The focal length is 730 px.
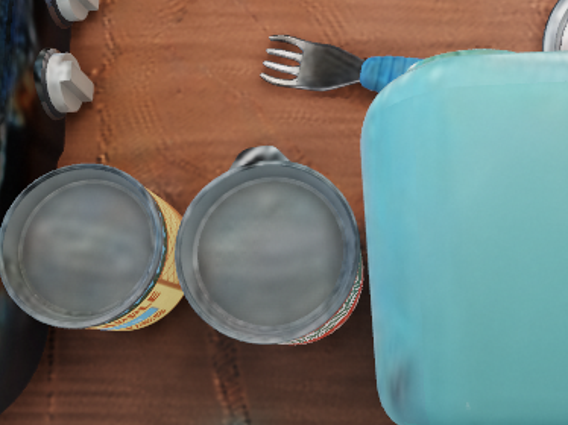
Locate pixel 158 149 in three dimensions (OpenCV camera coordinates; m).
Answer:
(-0.061, -0.031, 0.363)

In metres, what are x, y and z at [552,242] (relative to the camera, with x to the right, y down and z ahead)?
(0.067, 0.008, 0.179)

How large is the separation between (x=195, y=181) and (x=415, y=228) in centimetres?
18.4

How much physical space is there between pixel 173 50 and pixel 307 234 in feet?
0.494

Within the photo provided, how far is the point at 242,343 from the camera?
0.340 meters

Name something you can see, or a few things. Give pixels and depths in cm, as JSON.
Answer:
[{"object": "blue handled fork", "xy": [316, 64], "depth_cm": 35.8}, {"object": "tomato sauce can", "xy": [271, 217], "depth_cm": 27.3}, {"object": "stove knob", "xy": [63, 94], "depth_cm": 34.6}, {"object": "pineapple can", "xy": [88, 261], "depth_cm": 30.6}]

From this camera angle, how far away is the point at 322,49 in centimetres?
35.8

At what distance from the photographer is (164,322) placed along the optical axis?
0.347 m

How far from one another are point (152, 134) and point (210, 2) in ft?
0.247

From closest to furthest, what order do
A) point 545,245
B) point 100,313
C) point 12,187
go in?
point 545,245
point 100,313
point 12,187

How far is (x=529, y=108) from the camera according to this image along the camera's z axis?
186 mm

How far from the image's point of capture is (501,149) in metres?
0.186

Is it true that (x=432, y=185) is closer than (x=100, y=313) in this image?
Yes

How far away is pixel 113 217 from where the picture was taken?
308 millimetres

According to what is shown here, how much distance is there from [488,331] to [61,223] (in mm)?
195

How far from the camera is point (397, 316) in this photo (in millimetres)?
197

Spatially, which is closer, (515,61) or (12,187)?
(515,61)

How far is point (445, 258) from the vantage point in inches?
7.25
